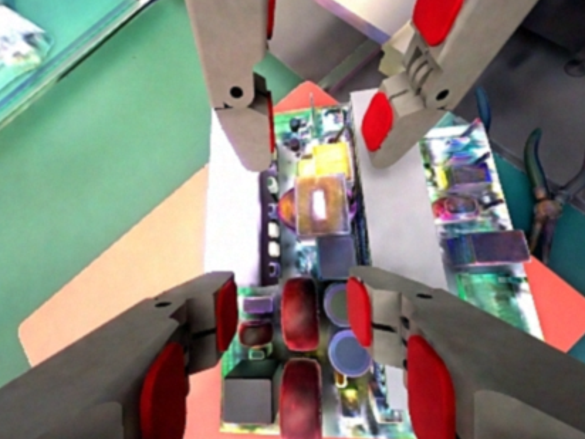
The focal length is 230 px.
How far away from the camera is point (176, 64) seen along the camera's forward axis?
1.188ft

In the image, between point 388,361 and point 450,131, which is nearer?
point 388,361

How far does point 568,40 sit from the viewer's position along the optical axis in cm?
90.3

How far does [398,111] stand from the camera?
0.13m

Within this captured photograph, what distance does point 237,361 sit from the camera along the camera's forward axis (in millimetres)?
234

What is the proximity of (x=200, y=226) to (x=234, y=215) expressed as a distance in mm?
101

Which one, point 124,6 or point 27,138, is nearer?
point 27,138

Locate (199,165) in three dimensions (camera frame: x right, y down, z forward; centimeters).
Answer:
(-12.6, -7.3, 31.3)

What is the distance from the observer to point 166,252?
10.82 inches

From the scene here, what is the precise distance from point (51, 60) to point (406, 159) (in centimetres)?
59.2

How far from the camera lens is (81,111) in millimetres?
365

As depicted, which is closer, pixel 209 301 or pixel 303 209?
pixel 209 301

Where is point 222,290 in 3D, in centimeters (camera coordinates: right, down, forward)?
(-3.5, 3.5, 11.5)

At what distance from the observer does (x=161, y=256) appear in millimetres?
274

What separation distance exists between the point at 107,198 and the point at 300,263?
28.6 centimetres

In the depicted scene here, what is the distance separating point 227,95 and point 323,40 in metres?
1.41

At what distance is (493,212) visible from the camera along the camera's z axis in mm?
236
